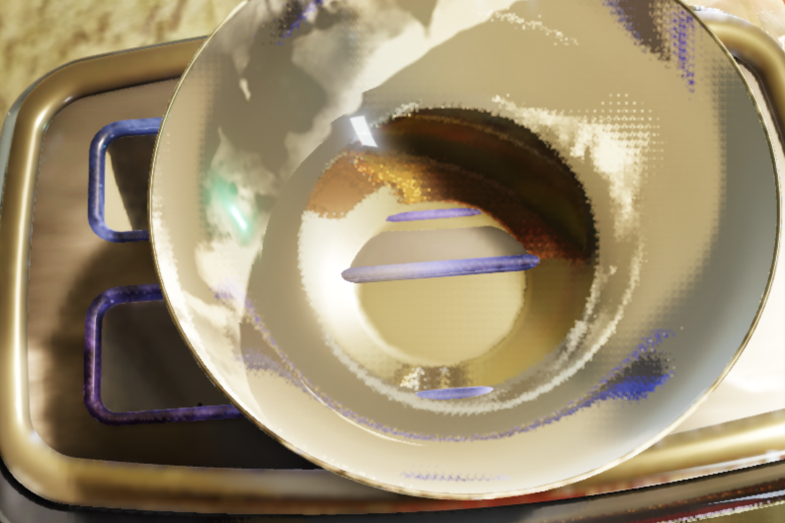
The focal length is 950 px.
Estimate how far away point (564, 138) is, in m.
0.229
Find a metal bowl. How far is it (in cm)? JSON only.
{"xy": [273, 162], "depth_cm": 22.7}
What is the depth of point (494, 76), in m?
0.229
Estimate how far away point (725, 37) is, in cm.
25.0
